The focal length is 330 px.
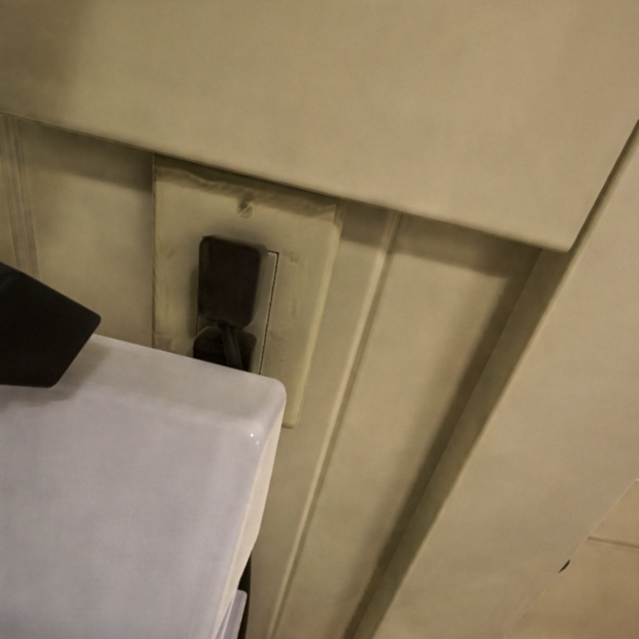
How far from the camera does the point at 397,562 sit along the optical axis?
0.742 ft

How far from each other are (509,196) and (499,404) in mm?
92

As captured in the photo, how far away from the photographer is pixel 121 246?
0.515 feet

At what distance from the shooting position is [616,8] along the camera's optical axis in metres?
0.10

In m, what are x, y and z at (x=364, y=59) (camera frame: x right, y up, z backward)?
(0.014, 0.084, -0.108)

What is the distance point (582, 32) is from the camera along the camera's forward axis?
0.336 feet

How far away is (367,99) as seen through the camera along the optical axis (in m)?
0.11

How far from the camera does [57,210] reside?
152 millimetres

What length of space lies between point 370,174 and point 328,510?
0.672 ft

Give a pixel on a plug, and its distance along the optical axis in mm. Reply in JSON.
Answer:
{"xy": [240, 265], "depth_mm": 125}

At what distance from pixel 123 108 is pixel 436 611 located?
324mm

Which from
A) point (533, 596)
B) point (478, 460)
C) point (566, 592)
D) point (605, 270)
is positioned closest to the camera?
point (605, 270)

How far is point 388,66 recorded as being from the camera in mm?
108

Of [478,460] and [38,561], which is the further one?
[478,460]

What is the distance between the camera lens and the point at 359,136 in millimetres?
117

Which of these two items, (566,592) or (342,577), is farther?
(566,592)

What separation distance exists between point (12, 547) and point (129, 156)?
15.1 cm

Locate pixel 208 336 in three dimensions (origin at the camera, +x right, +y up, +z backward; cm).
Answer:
(-4.8, -0.7, -14.4)
